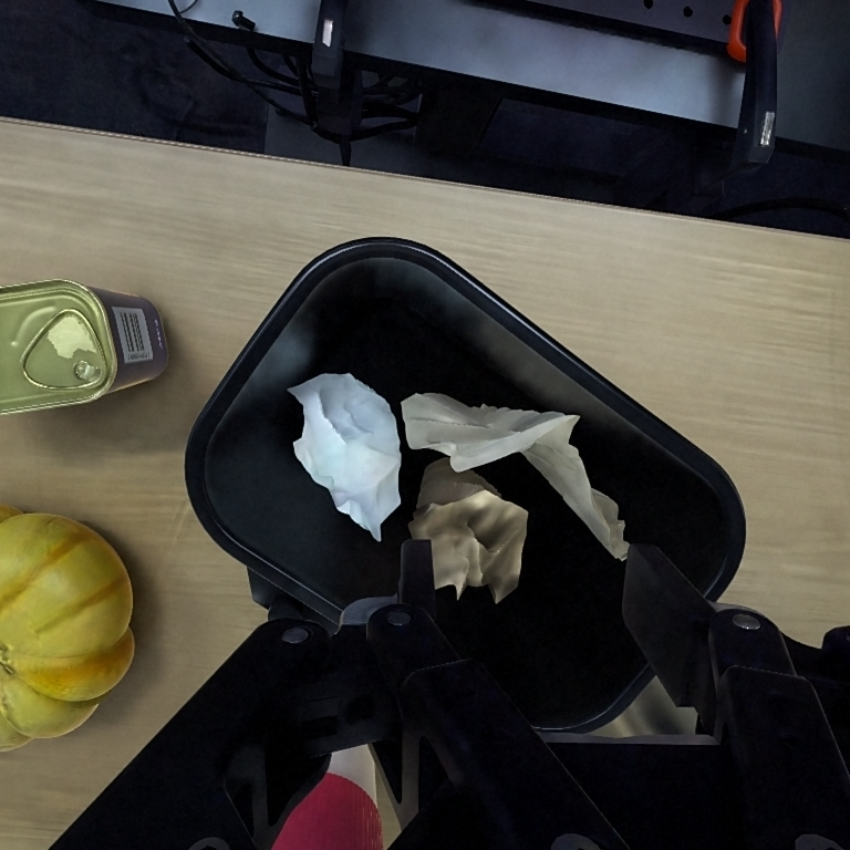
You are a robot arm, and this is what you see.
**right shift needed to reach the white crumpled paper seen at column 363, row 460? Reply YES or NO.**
NO

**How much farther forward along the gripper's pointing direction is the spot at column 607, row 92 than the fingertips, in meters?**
0.282 meters

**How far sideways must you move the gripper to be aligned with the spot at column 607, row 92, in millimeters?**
93 millimeters to the right

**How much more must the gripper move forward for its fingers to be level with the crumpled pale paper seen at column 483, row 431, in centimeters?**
8.5 centimeters

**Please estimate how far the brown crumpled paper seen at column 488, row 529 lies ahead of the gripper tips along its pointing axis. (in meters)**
0.096 meters

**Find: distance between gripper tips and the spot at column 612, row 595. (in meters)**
0.133 meters

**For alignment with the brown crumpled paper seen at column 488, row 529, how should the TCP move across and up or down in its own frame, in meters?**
0.002 meters to the right, 0.027 meters down

